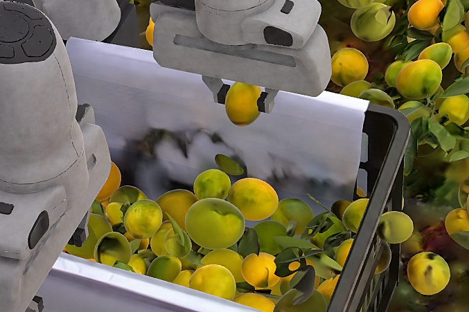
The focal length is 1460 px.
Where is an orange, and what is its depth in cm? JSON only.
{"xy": [244, 108], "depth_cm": 162.7}
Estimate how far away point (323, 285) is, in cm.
174.7
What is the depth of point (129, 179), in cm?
198.0
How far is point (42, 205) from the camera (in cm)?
118.7
